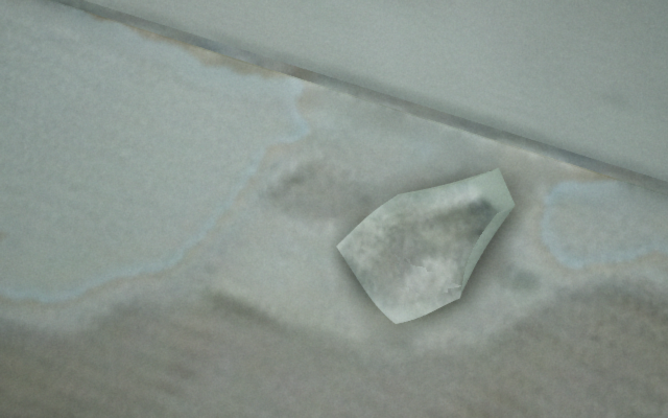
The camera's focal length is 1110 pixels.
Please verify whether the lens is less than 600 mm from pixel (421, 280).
Yes

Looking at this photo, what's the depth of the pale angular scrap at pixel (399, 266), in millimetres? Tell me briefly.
I'd estimate 299 mm.

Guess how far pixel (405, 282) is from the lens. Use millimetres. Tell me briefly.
Somewhere near 299 mm.

